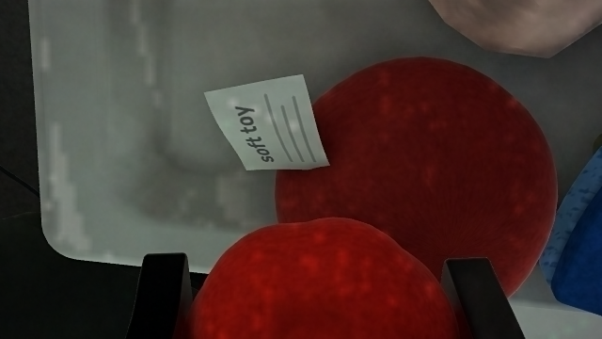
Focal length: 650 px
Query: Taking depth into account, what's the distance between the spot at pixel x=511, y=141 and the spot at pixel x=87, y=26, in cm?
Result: Approx. 12 cm
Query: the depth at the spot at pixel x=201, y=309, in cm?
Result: Approx. 9 cm
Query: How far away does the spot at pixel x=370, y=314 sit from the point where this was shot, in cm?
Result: Approx. 8 cm
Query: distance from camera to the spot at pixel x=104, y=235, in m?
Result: Approx. 0.21 m
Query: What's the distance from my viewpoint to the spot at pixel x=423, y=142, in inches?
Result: Approx. 6 in
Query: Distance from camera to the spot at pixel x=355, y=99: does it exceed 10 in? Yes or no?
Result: No
